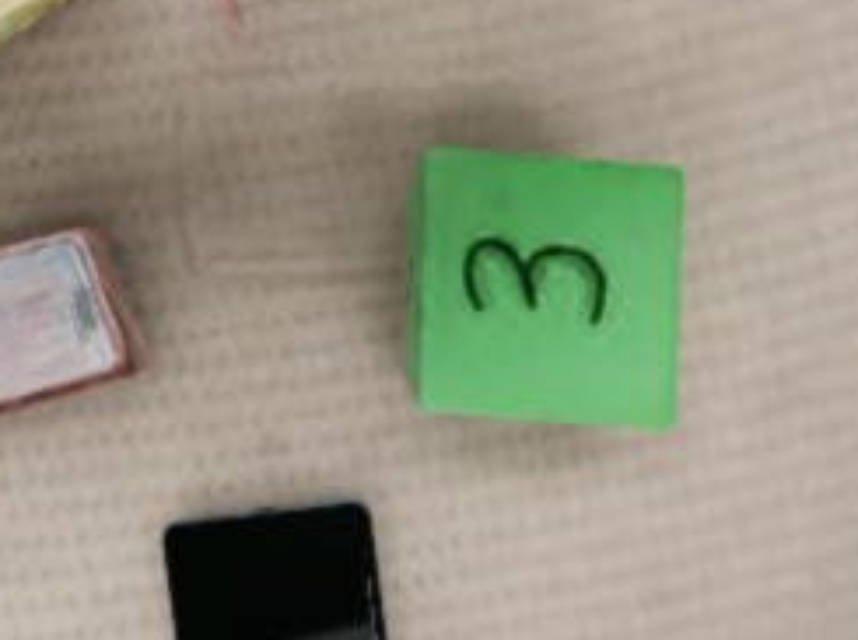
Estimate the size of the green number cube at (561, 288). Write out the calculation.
True size ≈ 7.4 cm
Edge pixels: (406, 281), (679, 295)
Size in the image = √((679 − 406)² + (295 − 281)²) = 273 px
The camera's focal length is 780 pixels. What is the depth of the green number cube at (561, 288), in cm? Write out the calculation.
Distance from the camera = focal length × true size ÷ size in the image = 780 × 7.4 ÷ 273 = 21.1 cm
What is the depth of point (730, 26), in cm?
27.8
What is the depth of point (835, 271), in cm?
28.0
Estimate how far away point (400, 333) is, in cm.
28.2
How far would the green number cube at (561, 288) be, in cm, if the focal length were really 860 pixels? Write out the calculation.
Distance from the camera = focal length × true size ÷ size in the image = 860 × 7.4 ÷ 273 = 23.3 cm
